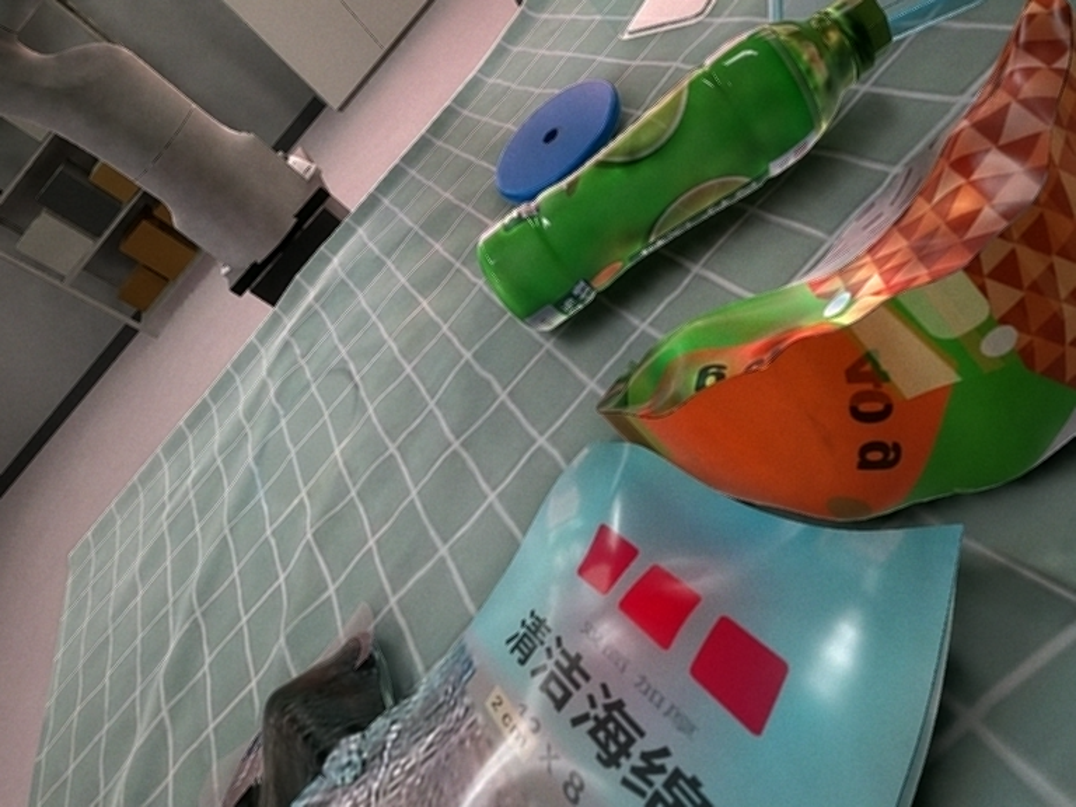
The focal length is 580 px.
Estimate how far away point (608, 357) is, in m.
0.30
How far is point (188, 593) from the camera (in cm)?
44.3
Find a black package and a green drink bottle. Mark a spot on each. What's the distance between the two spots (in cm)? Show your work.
Black package: at (304, 708), depth ≈ 25.9 cm
Green drink bottle: at (739, 84), depth ≈ 25.2 cm
Offset in the image plane ≈ 33.3 cm
Depth offset = 25.9 - 25.2 = 0.7 cm
Total distance = sqrt(offset in the image plane^2 + depth offset^2) = sqrt(33.3^2 + 0.7^2) = 33.3 cm
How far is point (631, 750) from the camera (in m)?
0.18
